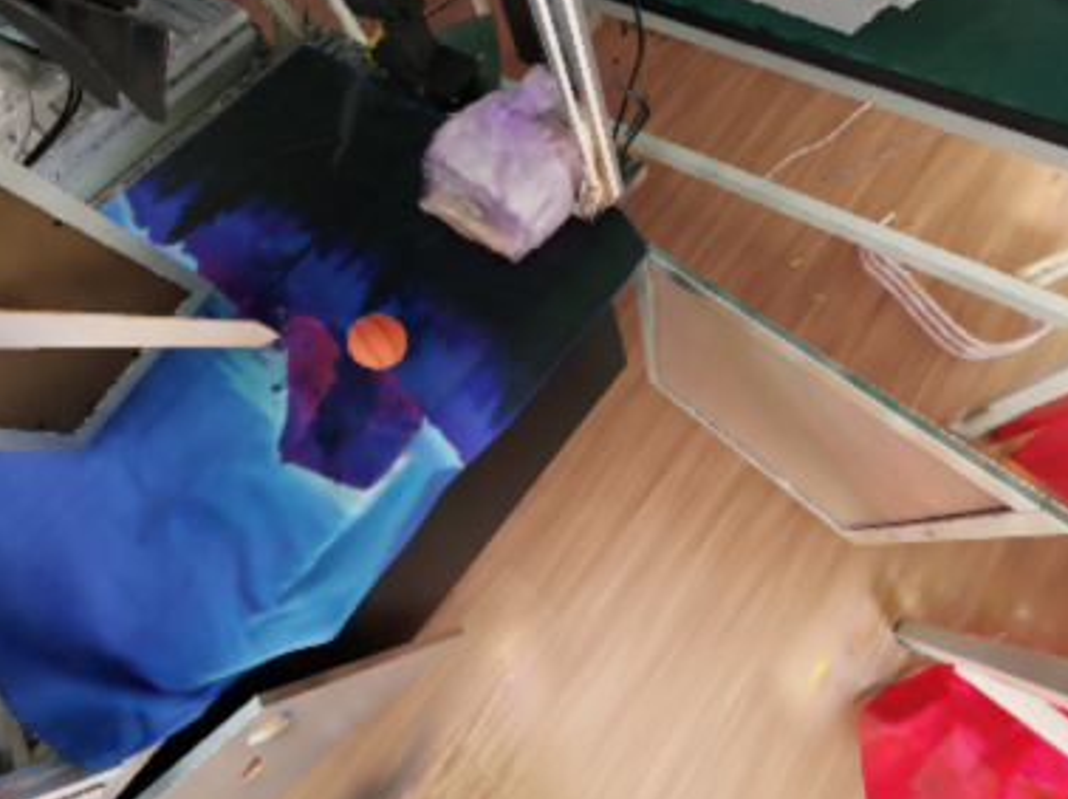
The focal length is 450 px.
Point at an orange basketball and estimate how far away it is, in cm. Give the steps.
Position in the image: (374, 331)
Edges: (356, 320), (396, 361)
Span in the image = √((396 − 356)² + (361 − 320)²) = 57 px
Actual span ≈ 5.9 cm
Depth = focal length × actual span ÷ span in the image = 450 × 5.9 ÷ 57 = 46.6 cm
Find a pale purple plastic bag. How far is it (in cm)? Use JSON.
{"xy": [495, 190], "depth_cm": 55.7}
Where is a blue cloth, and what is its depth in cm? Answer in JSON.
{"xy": [331, 458], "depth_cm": 49.6}
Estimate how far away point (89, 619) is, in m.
0.472
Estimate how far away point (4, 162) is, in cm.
37.8
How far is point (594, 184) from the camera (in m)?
0.536
